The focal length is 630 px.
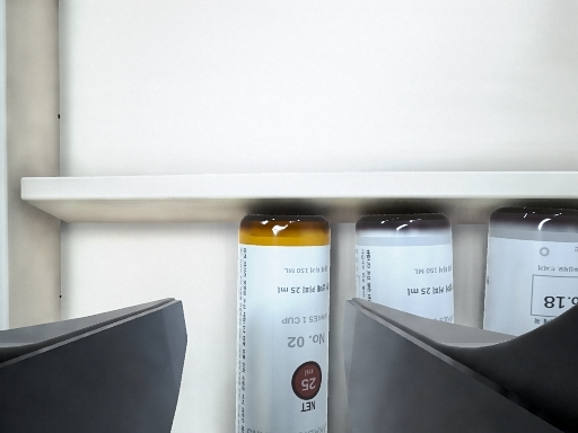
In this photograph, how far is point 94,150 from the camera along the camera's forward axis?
188mm

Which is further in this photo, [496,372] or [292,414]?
[292,414]

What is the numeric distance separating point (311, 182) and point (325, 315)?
3.4 centimetres

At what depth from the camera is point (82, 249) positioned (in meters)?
0.189

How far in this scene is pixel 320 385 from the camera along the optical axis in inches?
6.22

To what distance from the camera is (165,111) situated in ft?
0.601

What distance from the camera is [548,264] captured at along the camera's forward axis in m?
0.141

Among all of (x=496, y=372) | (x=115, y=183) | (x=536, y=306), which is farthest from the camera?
(x=115, y=183)

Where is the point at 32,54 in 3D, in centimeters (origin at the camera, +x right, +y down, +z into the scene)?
(-7.1, -4.5, 17.6)

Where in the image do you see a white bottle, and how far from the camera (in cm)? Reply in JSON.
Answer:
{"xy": [272, 376], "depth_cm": 15.3}

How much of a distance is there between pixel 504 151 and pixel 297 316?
0.227ft

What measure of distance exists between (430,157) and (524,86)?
0.030 m

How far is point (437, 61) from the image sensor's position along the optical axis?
168 millimetres

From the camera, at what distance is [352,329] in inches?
4.12

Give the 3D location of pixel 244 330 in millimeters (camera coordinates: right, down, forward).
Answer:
(-11, 29, 158)

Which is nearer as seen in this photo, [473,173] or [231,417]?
[473,173]

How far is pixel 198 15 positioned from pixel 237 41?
14 mm

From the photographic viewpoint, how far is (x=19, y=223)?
17.0cm
